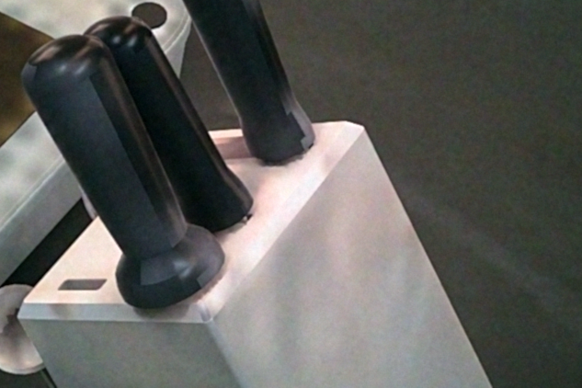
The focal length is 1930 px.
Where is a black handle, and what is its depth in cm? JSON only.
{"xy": [73, 87], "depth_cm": 39.3}
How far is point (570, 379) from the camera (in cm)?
57.7
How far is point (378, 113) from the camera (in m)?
0.646
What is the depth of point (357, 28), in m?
0.672
